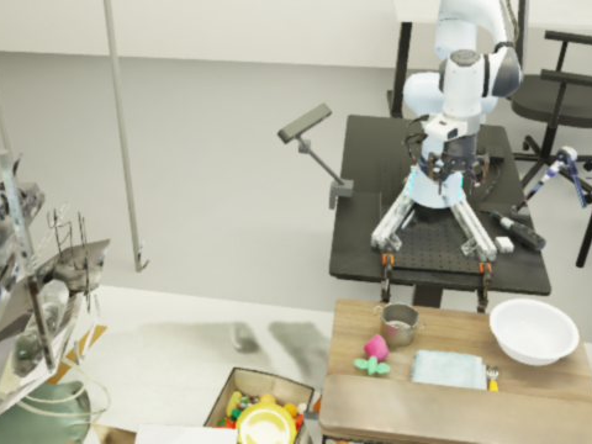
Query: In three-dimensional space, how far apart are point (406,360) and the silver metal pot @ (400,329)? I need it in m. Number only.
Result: 0.08
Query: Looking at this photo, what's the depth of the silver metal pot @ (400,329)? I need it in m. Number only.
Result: 1.72
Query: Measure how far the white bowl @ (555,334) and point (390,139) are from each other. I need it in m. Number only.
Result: 1.06
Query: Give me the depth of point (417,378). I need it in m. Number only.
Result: 1.64
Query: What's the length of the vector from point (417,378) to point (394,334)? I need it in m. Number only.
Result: 0.13
